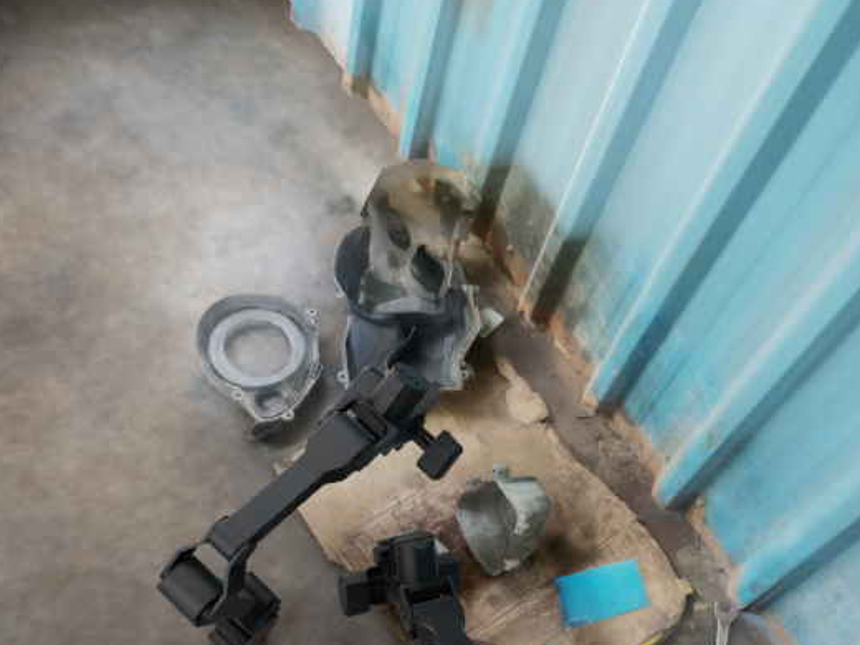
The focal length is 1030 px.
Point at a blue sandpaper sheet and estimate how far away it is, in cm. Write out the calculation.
Position in the image: (591, 591)
Opposite edges: (557, 603), (643, 583)
Size in the image = sqrt((643 - 557)^2 + (603 - 583)^2) = 88 px
Physical size ≈ 15.2 cm
Depth = focal length * physical size / size in the image = 1030 * 15.2 / 88 = 177.9 cm
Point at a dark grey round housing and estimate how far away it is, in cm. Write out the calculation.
Position in the image: (273, 310)
Opposite edges: (216, 386), (318, 317)
Size in the image = sqrt((318 - 216)^2 + (386 - 317)^2) = 123 px
Physical size ≈ 21.8 cm
Depth = focal length * physical size / size in the image = 1030 * 21.8 / 123 = 182.6 cm
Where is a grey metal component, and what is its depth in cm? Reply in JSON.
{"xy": [516, 508], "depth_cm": 162.1}
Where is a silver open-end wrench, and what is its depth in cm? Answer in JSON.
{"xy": [728, 617], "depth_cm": 179.1}
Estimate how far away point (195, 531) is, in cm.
164.1
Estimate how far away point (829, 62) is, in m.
1.21
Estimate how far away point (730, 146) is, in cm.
138.4
